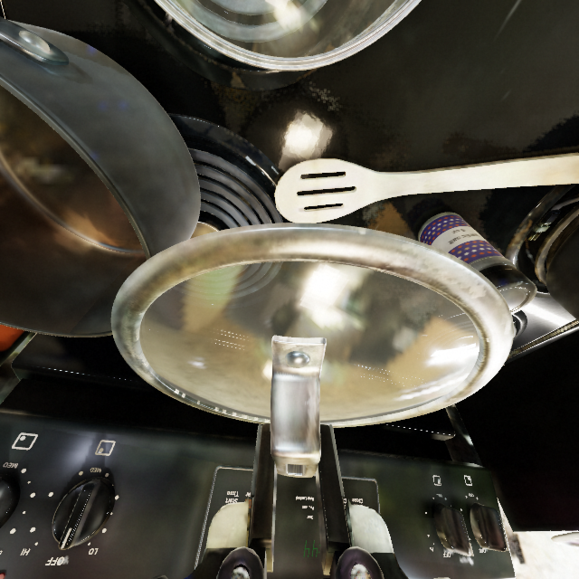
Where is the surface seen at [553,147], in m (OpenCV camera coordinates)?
(0.231, -0.125, 0.209)

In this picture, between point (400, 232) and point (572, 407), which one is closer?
point (400, 232)

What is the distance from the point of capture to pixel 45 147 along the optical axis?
0.196 meters

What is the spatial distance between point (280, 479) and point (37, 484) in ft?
0.804

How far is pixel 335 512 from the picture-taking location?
0.238 ft

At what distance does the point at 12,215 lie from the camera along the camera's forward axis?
0.208 metres

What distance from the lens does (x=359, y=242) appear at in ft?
0.199

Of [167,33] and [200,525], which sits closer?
[167,33]

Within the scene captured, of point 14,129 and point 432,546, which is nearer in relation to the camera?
point 14,129

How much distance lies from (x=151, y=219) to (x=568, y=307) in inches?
16.52

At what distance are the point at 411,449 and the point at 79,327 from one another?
0.573 meters

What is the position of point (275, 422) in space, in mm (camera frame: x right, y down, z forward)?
(-5, 47, 84)

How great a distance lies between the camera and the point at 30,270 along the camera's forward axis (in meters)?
0.203

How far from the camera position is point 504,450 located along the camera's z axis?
47.0 cm

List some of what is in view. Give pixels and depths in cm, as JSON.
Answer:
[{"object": "shiny pot lid", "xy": [200, 317], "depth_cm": 8.5}, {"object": "stove knob", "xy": [490, 535], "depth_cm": 35.3}, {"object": "slotted wooden spatula", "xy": [569, 166], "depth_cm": 20.9}]

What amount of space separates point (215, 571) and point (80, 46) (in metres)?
0.253

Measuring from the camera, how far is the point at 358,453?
355mm

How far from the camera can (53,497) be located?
0.224 metres
